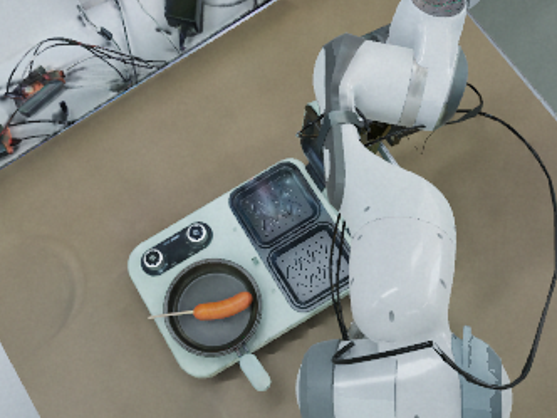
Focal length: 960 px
(1) Camera distance of the orange sausage skewer seen at column 225, row 308? Reply in plain English.
Solution: The orange sausage skewer seen at column 225, row 308 sits about 157 cm away.
(2) How much distance separates the camera from the spot at pixel column 200, row 324? Reply in plain English.
Solution: Approximately 160 cm.
(3) the spot at pixel column 403, row 34 vs the spot at pixel column 119, row 348, which is further away
Reply in plain English.
Solution: The spot at pixel column 119, row 348 lies farther out.
(4) how far the spot at pixel column 119, row 348 from the spot at pixel column 403, row 34
Reply in plain English.
Solution: Around 77 cm, point to point.
(5) What's the camera's distance to the spot at pixel column 83, row 301? Reply in plain English.
Solution: 168 cm from the camera.
(6) How far does the spot at pixel column 114, row 397 lie from the point of view of this shot? Reply in plain English.
Solution: I'd estimate 162 cm.
(7) Estimate depth: the spot at pixel column 267, row 24. Reply in plain English.
Solution: The spot at pixel column 267, row 24 sits about 182 cm away.
(8) What's the camera's distance to the spot at pixel column 544, row 203? Reply in plain English.
Solution: The depth is 166 cm.
